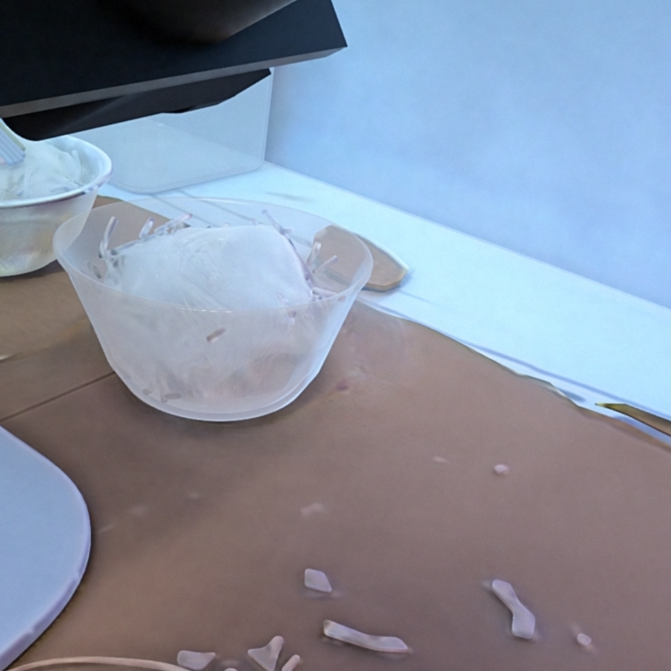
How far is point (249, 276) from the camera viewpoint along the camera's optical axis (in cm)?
27.8

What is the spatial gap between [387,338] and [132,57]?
0.262 metres

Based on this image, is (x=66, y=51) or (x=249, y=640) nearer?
(x=66, y=51)

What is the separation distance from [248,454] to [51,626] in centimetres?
9.5

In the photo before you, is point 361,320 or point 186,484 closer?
point 186,484

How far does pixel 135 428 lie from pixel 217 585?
82 millimetres

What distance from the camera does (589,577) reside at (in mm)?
256

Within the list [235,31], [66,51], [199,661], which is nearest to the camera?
[66,51]

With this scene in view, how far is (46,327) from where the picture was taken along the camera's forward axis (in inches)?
13.82

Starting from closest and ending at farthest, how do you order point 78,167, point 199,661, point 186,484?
point 199,661 < point 186,484 < point 78,167

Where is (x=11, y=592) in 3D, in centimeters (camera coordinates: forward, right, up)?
(21.4, -8.6, -6.8)

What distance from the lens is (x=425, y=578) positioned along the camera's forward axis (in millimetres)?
246

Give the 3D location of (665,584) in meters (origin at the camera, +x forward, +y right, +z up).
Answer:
(0.257, 0.103, -0.078)

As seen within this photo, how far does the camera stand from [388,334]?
0.375m

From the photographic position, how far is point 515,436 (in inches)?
12.62

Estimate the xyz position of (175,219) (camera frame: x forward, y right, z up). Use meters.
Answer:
(0.325, -0.063, 0.046)

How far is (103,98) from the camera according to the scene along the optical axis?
0.394 ft

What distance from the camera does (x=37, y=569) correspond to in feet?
0.729

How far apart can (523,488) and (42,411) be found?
0.578 feet

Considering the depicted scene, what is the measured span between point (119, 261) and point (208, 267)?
4.7 centimetres

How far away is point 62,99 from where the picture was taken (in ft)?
0.355

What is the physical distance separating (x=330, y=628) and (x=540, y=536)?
86 mm

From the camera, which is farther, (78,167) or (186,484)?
(78,167)
